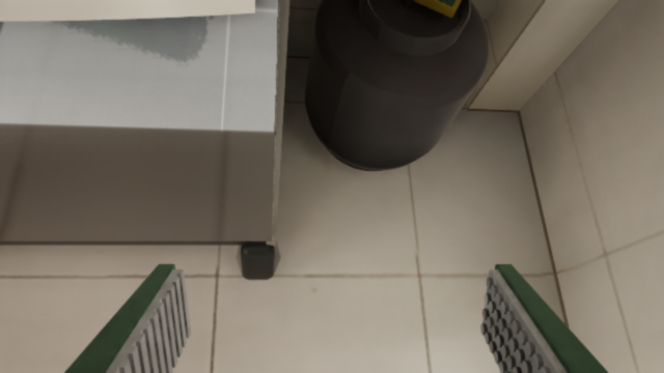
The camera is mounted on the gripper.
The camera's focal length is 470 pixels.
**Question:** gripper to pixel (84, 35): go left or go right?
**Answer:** Left

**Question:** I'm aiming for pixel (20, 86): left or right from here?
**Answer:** Left

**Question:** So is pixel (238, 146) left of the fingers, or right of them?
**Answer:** Left

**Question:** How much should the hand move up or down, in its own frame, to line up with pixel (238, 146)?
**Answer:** Down by 6.0 centimetres

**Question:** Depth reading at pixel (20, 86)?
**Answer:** 43.5 centimetres

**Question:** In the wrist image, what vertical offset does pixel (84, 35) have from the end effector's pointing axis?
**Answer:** Up by 6.9 centimetres

